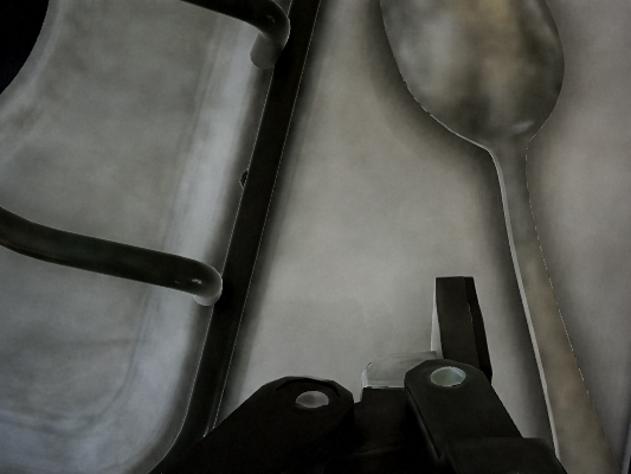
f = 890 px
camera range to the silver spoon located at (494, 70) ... 200 millimetres
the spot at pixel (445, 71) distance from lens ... 201 millimetres
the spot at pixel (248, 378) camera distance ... 204 millimetres
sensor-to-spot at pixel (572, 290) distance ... 219 millimetres
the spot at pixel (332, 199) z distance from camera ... 212 millimetres
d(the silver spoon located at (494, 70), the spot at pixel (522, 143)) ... 19 millimetres
